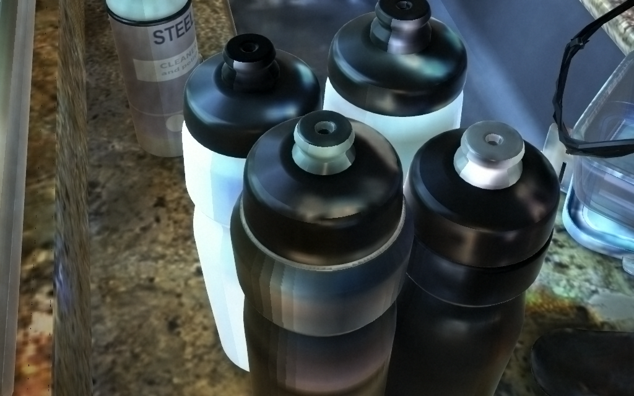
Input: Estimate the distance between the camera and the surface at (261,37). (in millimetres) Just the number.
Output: 332
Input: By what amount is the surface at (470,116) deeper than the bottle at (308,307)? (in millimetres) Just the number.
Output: 759
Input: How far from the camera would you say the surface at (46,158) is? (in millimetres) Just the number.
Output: 472
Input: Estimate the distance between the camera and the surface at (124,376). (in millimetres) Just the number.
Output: 477
